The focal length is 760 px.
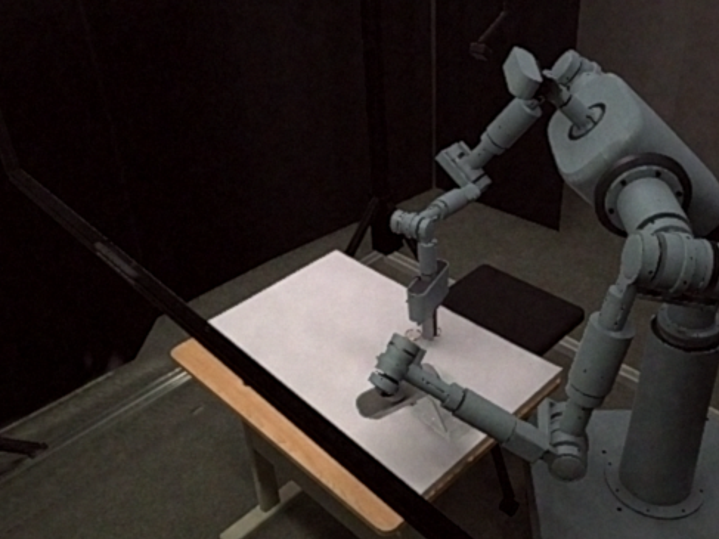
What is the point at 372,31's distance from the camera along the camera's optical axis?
115.08 inches

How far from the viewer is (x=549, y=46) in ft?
10.416

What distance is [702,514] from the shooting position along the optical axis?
1.890 meters

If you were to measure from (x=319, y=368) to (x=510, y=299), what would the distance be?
0.751m

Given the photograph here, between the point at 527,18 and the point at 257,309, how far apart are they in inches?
74.69

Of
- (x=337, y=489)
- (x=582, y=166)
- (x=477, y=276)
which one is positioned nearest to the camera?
(x=582, y=166)

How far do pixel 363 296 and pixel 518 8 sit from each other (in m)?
1.758

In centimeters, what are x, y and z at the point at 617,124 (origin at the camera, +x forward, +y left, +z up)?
(133.3, -45.8, 25.6)

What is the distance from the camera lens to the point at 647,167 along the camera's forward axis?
1281 millimetres

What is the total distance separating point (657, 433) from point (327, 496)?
0.829 metres

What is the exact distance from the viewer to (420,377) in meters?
1.261

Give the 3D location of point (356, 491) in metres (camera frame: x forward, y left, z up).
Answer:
(1.571, 0.006, -0.454)

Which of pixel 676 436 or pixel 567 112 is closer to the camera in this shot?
pixel 567 112

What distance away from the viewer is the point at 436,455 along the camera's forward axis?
5.267 ft

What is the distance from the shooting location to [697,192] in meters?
1.368

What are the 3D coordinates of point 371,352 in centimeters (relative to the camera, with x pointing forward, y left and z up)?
(189.6, -2.9, -20.6)

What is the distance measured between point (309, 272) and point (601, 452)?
0.951m

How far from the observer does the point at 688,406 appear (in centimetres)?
172.4

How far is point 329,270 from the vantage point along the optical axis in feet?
7.223

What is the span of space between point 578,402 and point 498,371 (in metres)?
0.540

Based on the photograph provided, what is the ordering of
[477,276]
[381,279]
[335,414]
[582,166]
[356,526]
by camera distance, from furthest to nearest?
[477,276]
[381,279]
[356,526]
[335,414]
[582,166]

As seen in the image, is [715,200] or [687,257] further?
[715,200]

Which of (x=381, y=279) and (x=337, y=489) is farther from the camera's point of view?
(x=381, y=279)
